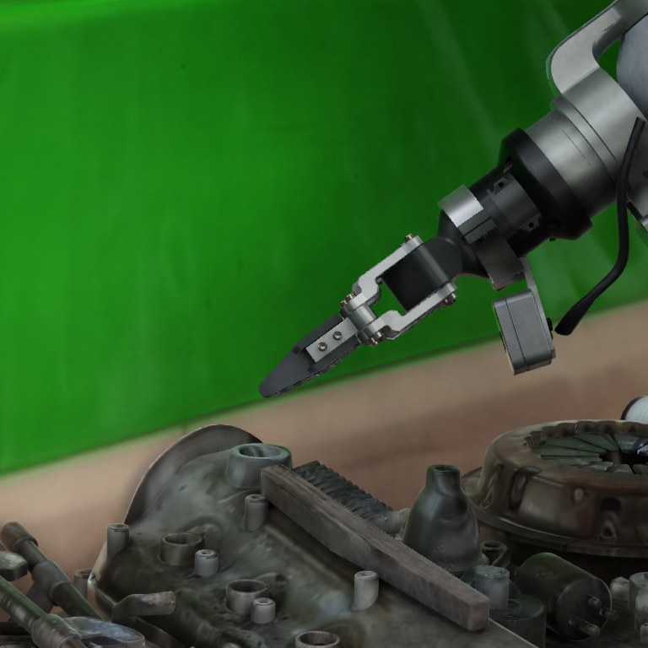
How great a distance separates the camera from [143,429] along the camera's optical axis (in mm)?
1334

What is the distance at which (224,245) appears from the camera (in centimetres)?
135.3

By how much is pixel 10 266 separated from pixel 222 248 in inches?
6.29

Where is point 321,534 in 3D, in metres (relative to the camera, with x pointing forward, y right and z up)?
(1.215, -0.002, -0.122)

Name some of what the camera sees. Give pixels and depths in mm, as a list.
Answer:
- starter solenoid [584,599]: 1247 mm

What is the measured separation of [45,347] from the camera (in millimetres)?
1276

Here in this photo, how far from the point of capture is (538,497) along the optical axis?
53.98 inches

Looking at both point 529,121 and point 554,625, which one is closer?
point 554,625

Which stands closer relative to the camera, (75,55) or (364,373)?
(75,55)

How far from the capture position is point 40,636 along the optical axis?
111.6 centimetres

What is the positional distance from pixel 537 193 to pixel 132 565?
340 mm

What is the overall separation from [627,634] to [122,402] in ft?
1.129

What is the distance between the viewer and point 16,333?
1.260 m

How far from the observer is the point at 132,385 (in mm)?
1323

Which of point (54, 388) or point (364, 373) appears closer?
point (54, 388)

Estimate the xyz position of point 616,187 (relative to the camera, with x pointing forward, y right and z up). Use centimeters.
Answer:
(114.9, 16.0, 7.5)

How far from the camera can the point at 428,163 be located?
145.9 cm

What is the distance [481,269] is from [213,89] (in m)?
0.263
